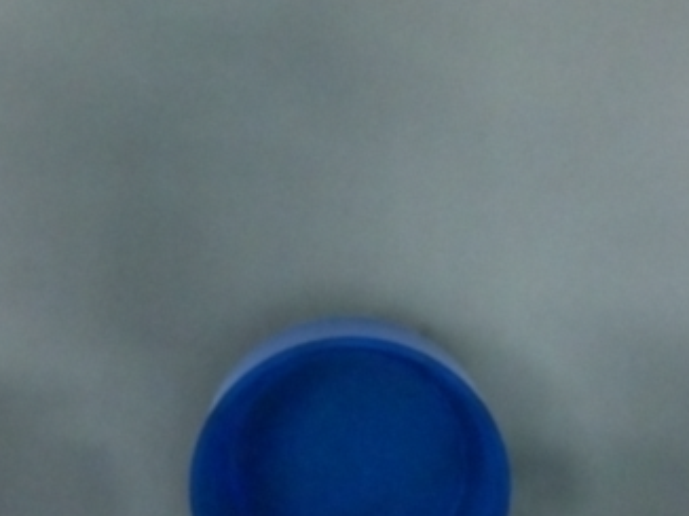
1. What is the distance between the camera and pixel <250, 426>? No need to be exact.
6 inches
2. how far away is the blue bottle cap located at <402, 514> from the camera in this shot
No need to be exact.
6 inches
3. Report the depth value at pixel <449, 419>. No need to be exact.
6 inches
